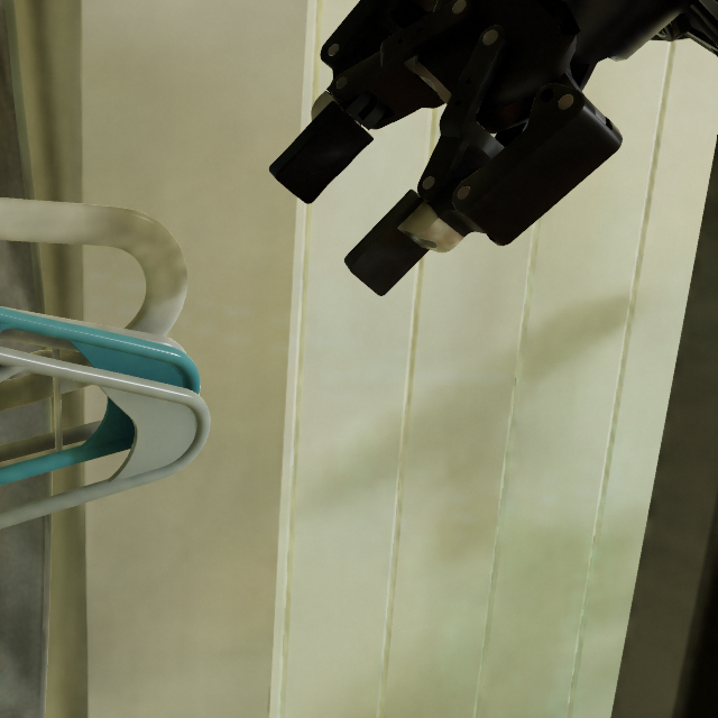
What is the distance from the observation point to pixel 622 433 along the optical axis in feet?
5.581

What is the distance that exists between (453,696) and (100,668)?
19.53 inches

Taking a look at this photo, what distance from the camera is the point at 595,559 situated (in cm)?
177.2

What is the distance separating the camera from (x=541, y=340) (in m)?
1.619

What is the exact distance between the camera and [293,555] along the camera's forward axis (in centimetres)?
165.8

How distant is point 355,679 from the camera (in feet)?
5.765

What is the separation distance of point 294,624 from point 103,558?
0.395 meters

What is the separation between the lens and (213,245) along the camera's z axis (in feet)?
4.018

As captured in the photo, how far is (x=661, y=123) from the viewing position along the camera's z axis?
154.3 centimetres

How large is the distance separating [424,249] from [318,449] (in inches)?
30.94

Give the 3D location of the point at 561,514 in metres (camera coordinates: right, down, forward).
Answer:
(0.154, 0.118, 1.729)

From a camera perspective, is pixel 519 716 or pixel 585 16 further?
pixel 519 716

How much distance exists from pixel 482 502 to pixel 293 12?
618mm

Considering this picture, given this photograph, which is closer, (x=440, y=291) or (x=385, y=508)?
(x=440, y=291)

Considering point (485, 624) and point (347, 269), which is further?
point (485, 624)

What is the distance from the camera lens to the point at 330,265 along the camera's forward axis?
1.515 meters

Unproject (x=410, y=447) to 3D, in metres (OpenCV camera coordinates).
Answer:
(0.037, 0.063, 1.635)
